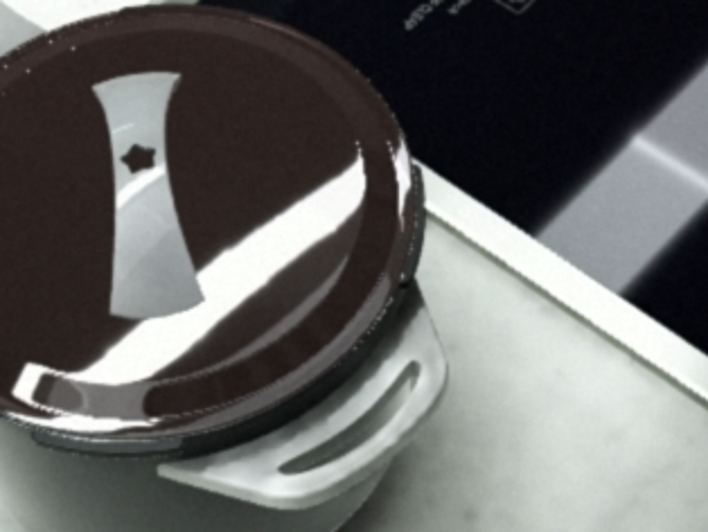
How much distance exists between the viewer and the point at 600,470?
44.8 cm

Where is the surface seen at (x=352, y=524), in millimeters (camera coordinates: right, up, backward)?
(0, -61, -443)

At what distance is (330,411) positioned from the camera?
14.90 inches

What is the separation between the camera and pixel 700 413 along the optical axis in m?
0.455

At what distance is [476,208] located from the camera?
19.15 inches

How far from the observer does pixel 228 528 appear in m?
0.406

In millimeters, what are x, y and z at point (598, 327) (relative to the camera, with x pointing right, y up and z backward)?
(61, -15, -465)

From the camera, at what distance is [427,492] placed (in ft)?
1.464

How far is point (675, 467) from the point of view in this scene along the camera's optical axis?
447 mm

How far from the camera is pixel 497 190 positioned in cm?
48.9
